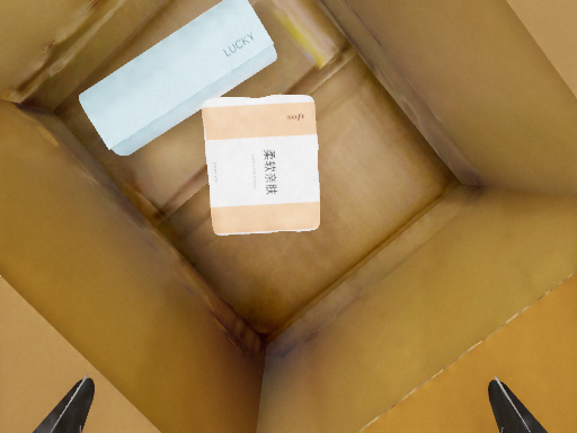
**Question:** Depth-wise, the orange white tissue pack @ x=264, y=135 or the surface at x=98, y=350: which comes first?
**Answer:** the surface at x=98, y=350

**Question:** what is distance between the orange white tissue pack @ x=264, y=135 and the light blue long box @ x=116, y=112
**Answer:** 11.9 cm

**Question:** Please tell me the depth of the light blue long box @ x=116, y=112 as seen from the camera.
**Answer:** 29.2 cm

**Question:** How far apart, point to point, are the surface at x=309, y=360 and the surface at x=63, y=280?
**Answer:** 16.7 cm

